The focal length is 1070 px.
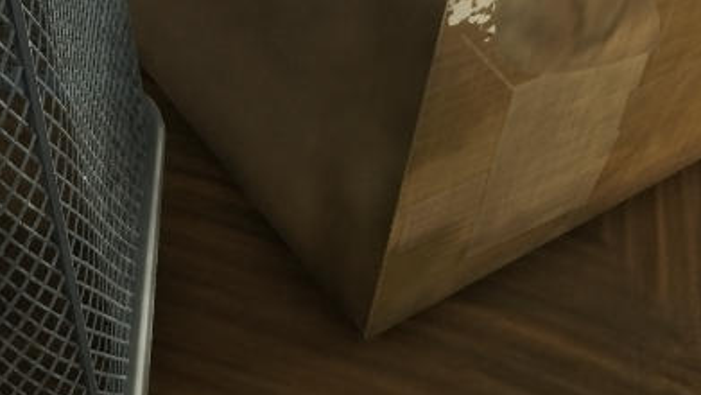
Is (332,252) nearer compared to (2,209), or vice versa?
(2,209)

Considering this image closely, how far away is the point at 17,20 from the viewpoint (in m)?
0.129

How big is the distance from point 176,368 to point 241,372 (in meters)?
0.015

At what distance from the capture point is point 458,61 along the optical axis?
0.689 feet

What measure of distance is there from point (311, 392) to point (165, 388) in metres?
0.033

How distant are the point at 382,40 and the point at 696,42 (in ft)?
0.327

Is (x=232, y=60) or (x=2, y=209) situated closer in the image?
(x=2, y=209)

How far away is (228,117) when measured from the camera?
0.288m

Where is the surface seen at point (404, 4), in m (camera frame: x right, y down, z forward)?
(0.010, -0.037, 0.206)

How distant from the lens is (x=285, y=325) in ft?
0.889

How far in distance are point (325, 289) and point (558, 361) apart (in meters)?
0.062

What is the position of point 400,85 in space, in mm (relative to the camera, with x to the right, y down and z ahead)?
(10, -23, 217)

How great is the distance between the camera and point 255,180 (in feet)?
0.946

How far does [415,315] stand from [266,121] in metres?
0.062

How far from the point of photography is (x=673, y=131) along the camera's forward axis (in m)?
0.301

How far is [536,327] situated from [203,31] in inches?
4.56

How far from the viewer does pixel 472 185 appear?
0.814 ft

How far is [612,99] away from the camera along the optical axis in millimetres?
262

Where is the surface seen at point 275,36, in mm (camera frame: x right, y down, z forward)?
(-17, -37, 251)

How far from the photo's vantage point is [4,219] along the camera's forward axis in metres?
0.282
